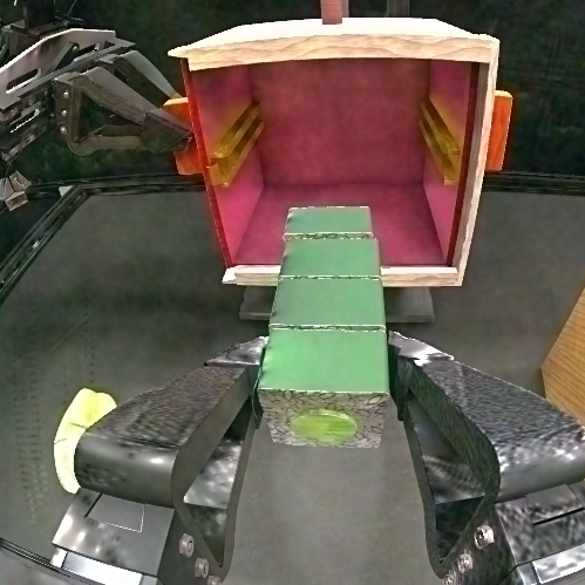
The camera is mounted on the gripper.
How far away from the viewer does the green rectangular block located at [349, 260] sit? Tell me briefly.

About 5.3 inches from the camera.

Which one is closer up, the spot at pixel [582, 385] or the spot at pixel [569, 307]? Tell me briefly.

The spot at pixel [582, 385], by the look of it.

Depth reading at the red box located at [253, 101]? Answer in a sentence.

That's 10.6 inches.

depth of the spot at pixel [503, 246]
Tell me briefly.

13.3 inches or so.

Does the gap between the lens and the spot at pixel [550, 253] exceed 9 inches?

Yes

